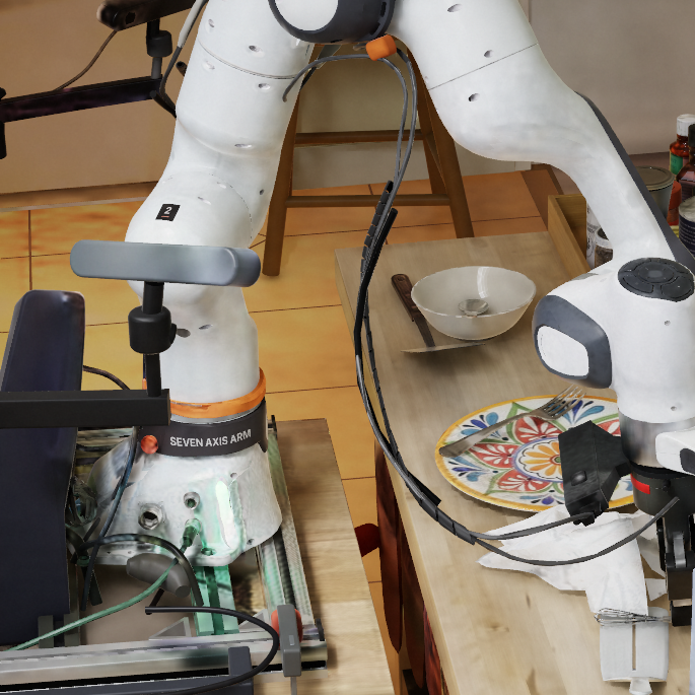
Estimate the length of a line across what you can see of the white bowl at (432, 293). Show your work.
Physical size ~ 13.0 cm
Edge pixels: (415, 303), (529, 303)
Size in pixels = 529 - 415 = 114 px
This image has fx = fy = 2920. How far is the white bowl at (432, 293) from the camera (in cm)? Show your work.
Distance from the camera = focal length * physical size / size in pixels = 2920 * 13.0 / 114 = 333.0 cm
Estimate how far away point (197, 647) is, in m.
2.828
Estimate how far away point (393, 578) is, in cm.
349.7
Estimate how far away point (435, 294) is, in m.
3.399
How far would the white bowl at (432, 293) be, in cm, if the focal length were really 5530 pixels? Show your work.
Distance from the camera = focal length * physical size / size in pixels = 5530 * 13.0 / 114 = 630.6 cm
